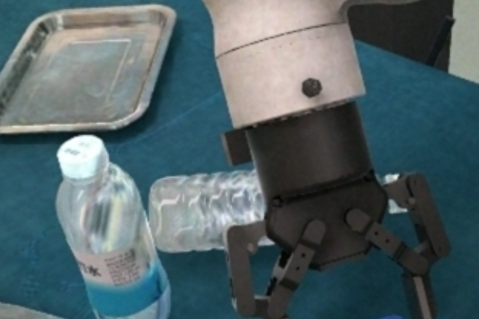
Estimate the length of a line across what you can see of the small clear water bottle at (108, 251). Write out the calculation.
True size ≈ 5.3 cm
Endpoints: (78, 262), (151, 237)
Size in pixels = √((151 - 78)² + (262 - 237)²) = 77 px
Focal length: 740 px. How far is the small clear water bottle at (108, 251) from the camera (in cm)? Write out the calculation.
Distance = focal length × true size / size in pixels = 740 × 5.3 / 77 = 50.9 cm
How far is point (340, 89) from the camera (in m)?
0.443
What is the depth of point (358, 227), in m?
0.470
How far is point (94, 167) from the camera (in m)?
0.470
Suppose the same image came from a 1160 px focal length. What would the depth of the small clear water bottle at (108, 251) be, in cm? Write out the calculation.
Distance = focal length × true size / size in pixels = 1160 × 5.3 / 77 = 79.8 cm
